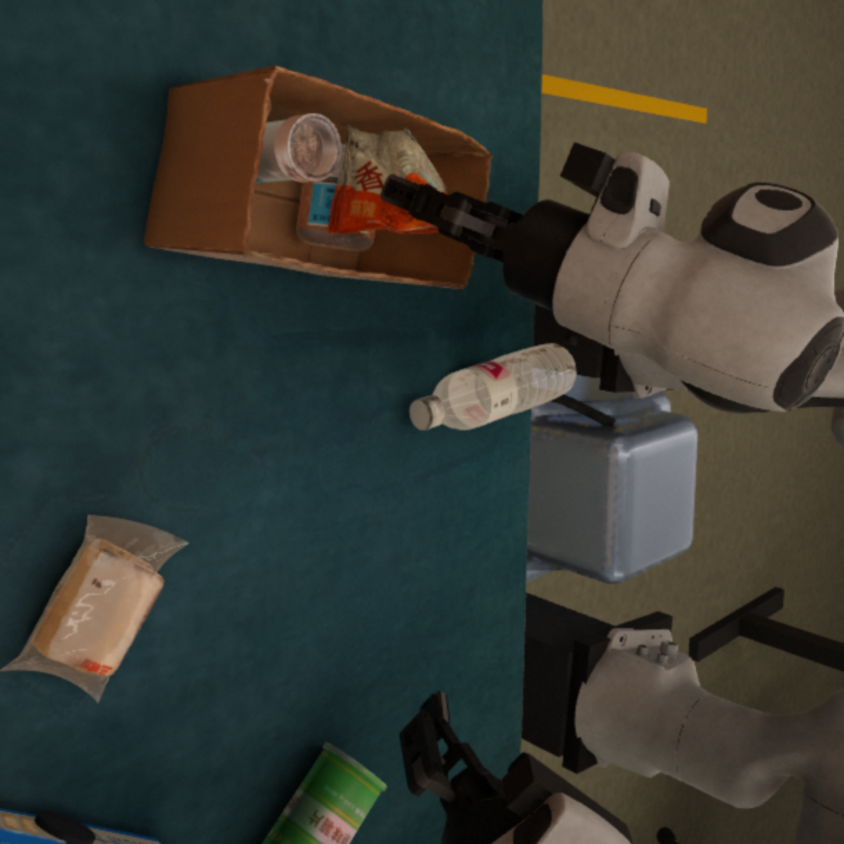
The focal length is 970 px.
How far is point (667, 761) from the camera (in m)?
1.172
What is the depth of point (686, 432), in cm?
135.3
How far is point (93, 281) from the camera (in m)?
0.742
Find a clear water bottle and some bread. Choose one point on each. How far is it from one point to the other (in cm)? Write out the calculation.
Clear water bottle: pixel (549, 379), depth ≈ 105.6 cm
Bread: pixel (132, 559), depth ≈ 73.9 cm
Offset in the image plane ≈ 37.3 cm
Depth offset = 105.6 − 73.9 = 31.7 cm
Total distance = √(offset in the image plane² + depth offset²) = √(37.3² + 31.7²) = 49.0 cm
